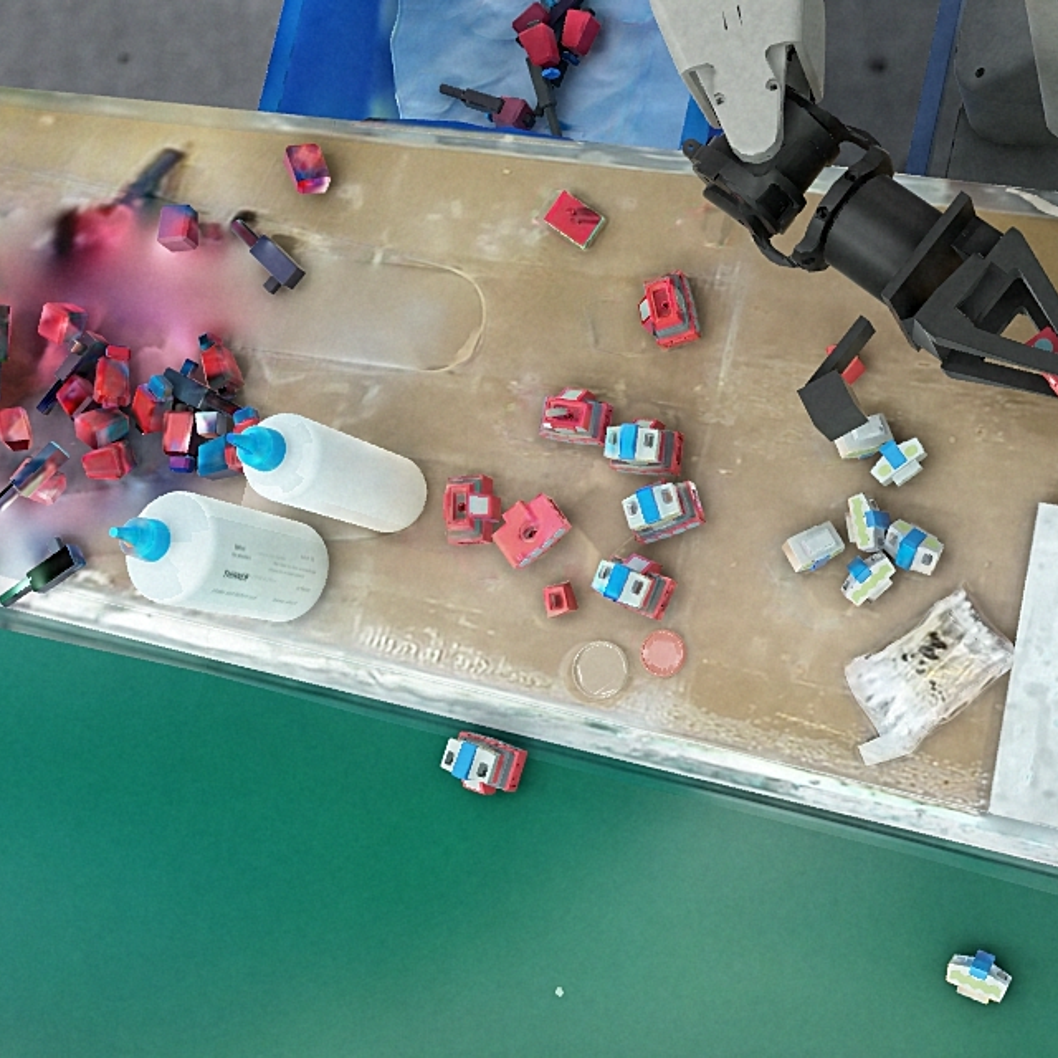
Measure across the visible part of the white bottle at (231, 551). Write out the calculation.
True span ≈ 7.4 cm
Edges: (215, 611), (243, 507)
Span in the image = √((243 - 215)² + (611 - 507)²) = 108 px
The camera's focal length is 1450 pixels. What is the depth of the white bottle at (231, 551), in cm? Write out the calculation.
Depth = focal length · true span / span in the image = 1450 · 7.4 / 108 = 99.4 cm
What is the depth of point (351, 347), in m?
1.116
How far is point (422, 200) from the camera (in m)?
1.116
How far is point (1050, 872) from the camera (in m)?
0.909
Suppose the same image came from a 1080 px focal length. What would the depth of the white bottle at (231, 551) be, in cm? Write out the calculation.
Depth = focal length · true span / span in the image = 1080 · 7.4 / 108 = 74.0 cm
